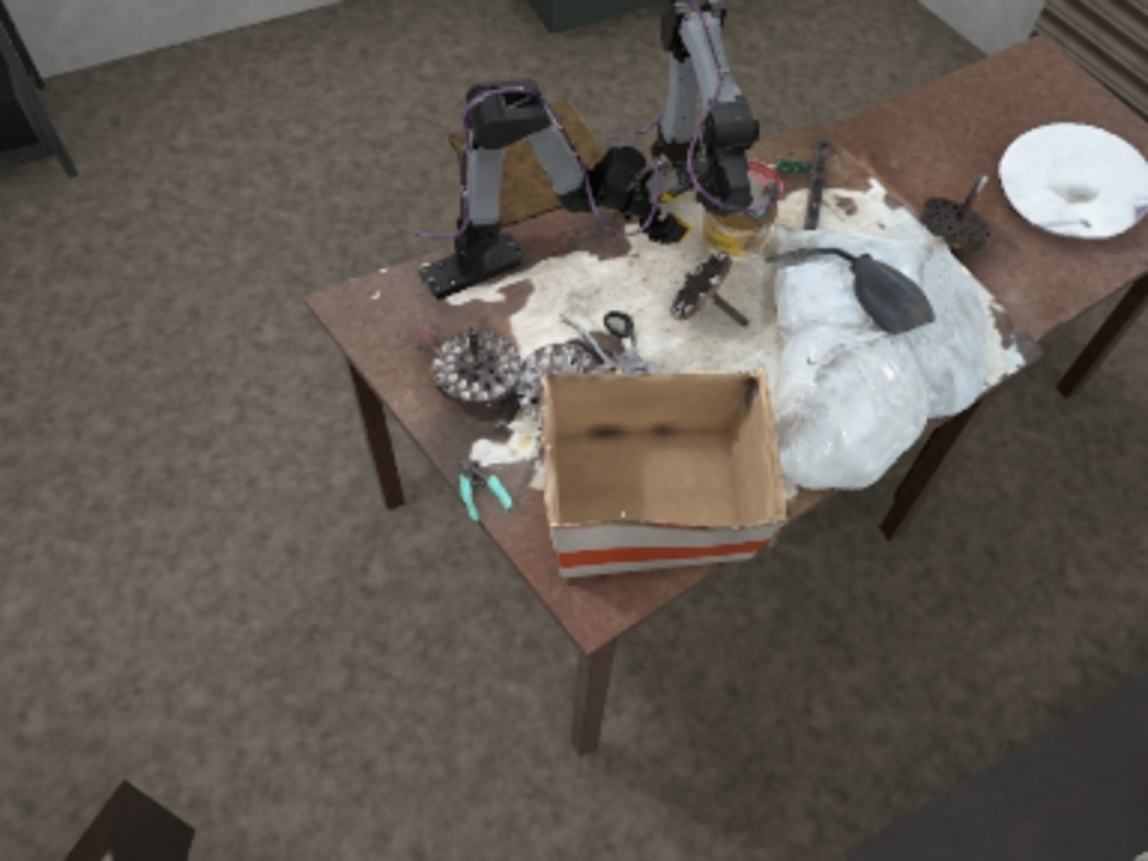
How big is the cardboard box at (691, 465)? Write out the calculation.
Physical span ≈ 37.5 cm
Edges: (544, 477), (779, 458)
Apparent span = √((779 − 544)² + (477 − 458)²) = 236 px
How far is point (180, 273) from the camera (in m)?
3.084
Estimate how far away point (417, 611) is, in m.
2.644
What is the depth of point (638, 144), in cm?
349.4
